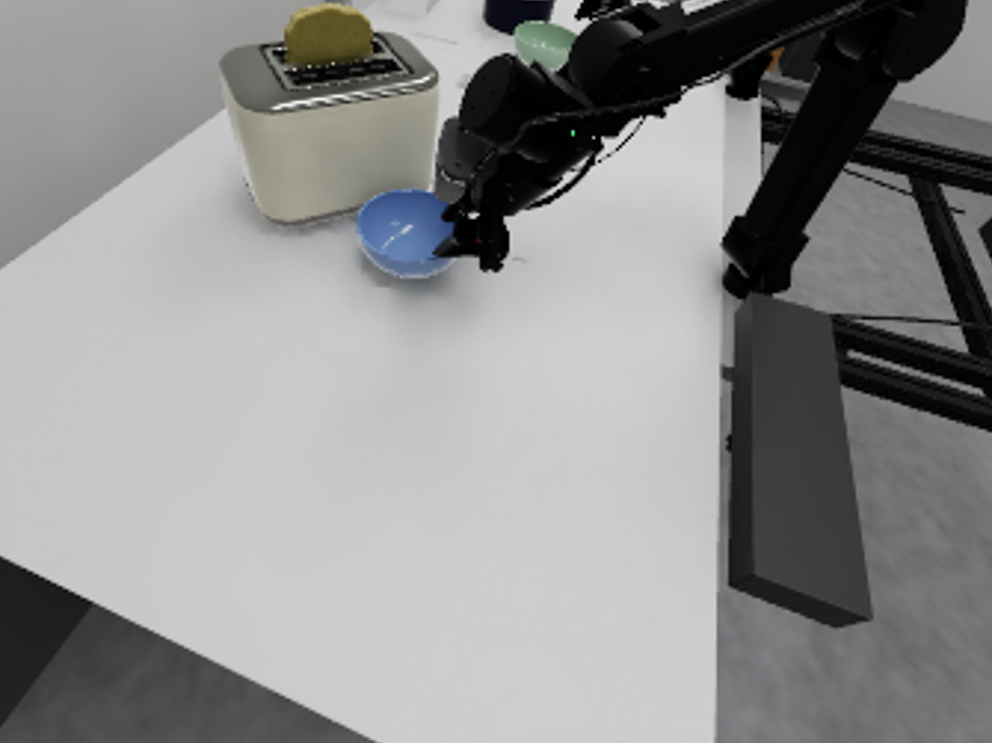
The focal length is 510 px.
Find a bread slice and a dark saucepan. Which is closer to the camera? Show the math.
Bread slice: pixel (336, 37), depth ≈ 59.7 cm
Dark saucepan: pixel (507, 10), depth ≈ 110.5 cm
Compare the depths: 59.7 < 110.5
Answer: bread slice
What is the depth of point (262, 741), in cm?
90.6
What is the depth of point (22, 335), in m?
0.531
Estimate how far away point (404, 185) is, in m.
0.686
